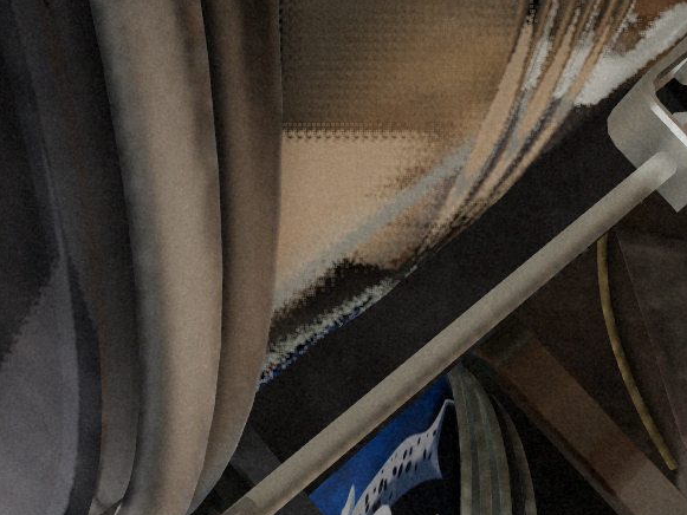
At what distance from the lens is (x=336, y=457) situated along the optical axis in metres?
0.184

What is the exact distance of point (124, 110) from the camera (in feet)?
0.328

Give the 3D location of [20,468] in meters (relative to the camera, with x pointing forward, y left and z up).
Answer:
(0.174, 0.041, -0.027)

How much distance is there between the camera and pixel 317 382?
1.852 feet

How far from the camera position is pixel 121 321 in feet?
0.414

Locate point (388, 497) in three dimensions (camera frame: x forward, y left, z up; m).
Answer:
(0.934, -0.031, -0.166)

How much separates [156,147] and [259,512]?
86 millimetres

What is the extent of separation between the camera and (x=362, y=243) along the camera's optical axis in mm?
168

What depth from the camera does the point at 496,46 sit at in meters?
0.155

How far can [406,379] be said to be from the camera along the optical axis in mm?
191

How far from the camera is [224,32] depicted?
10.2 centimetres

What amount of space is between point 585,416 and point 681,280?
16.5 centimetres

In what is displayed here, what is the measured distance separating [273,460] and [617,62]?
278mm
